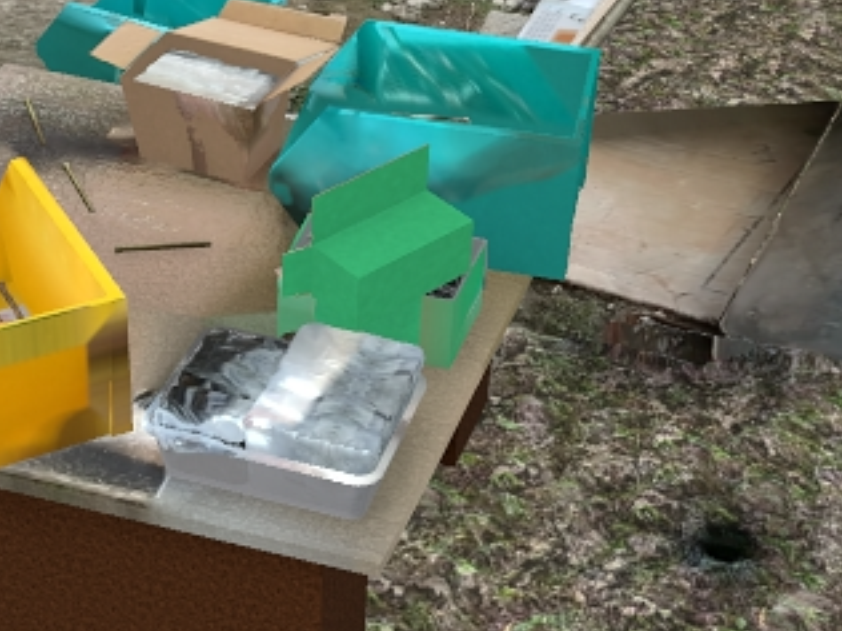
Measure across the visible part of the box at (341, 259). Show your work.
Actual size ≈ 13.5 cm
Edge pixels: (282, 290), (447, 204)
Size in pixels = sqrt((447 - 282)^2 + (290 - 204)^2) = 186 px
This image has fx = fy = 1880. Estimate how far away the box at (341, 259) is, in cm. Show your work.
Depth = focal length * actual size / size in pixels = 1880 * 13.5 / 186 = 136.5 cm
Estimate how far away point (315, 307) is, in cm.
137.1
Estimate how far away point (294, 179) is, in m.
1.47
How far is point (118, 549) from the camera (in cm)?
132.6
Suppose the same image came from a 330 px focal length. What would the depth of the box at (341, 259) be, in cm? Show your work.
Depth = focal length * actual size / size in pixels = 330 * 13.5 / 186 = 24.0 cm
